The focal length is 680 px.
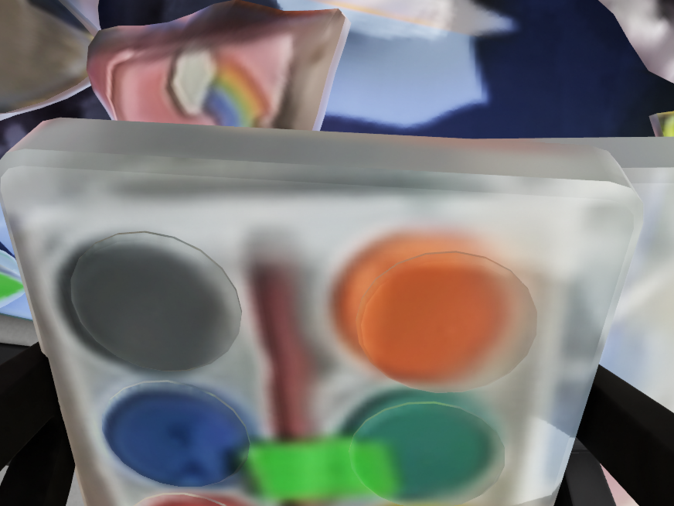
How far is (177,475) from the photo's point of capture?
0.351 ft

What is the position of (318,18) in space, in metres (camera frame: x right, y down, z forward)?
(-0.006, -0.078, 0.227)

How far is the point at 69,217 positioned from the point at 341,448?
51mm

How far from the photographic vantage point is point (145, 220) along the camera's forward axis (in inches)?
3.25

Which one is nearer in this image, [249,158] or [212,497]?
[249,158]

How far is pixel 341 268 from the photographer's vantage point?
0.276ft

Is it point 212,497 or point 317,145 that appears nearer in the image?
point 317,145

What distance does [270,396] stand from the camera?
9.7cm

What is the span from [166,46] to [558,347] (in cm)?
18.5

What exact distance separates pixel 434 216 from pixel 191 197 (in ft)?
0.09

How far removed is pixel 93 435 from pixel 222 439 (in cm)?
2.1

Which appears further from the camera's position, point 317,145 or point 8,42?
point 8,42

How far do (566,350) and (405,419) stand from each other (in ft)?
0.08

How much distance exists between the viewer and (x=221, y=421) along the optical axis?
0.10m

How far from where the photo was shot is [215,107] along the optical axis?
0.22 meters

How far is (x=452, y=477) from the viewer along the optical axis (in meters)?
0.10

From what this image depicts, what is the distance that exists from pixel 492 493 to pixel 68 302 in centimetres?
6.9

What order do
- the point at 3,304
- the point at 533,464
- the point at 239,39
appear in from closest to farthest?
1. the point at 533,464
2. the point at 239,39
3. the point at 3,304

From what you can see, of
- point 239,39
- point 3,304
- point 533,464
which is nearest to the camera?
point 533,464

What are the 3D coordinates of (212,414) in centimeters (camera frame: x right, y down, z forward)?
(-1.8, 2.4, 9.9)

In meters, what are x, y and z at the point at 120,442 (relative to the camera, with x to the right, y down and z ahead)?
(-0.033, 0.029, 0.104)

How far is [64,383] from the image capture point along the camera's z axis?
0.10 meters

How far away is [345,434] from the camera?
3.94 inches
